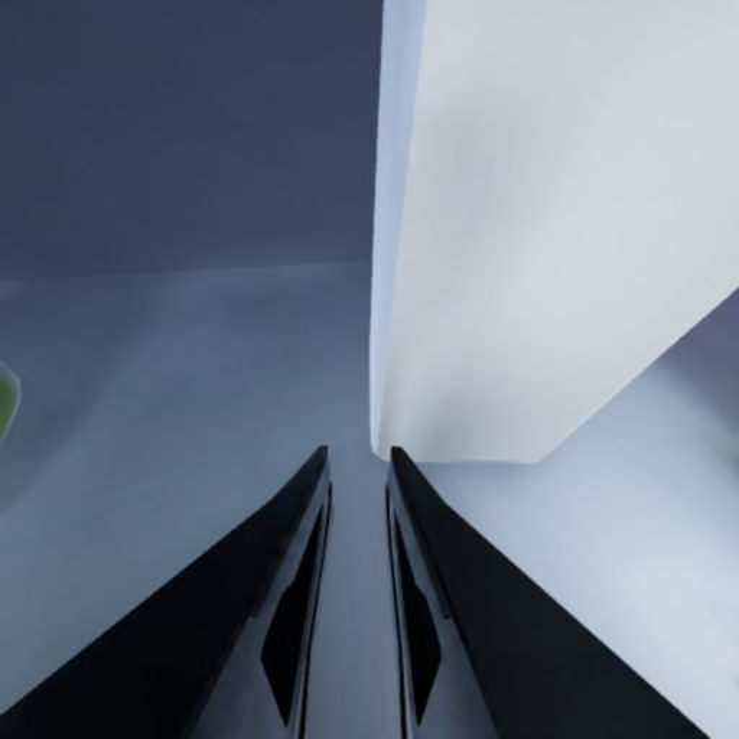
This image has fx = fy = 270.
Prompt: Say which is more distant from the camera: the surface at (417,612) or the surface at (557,684).
Response: Of the pair the surface at (417,612) and the surface at (557,684), the one farther out is the surface at (417,612).

Prompt: Report the depth value at the surface at (116,634).
Response: The camera is separated from the surface at (116,634) by 31 mm.

Prompt: What is the depth value of the surface at (482,446)?
Response: Relative to the camera, the surface at (482,446) sits at a depth of 96 mm.

Prompt: In three-dimensional space, how far apart are the surface at (417,612) and the surface at (139,687)?
Response: The Euclidean distance from the surface at (417,612) to the surface at (139,687) measures 61 mm.

Prompt: Let me know the depth of the surface at (700,266).
Response: Relative to the camera, the surface at (700,266) sits at a depth of 47 mm.

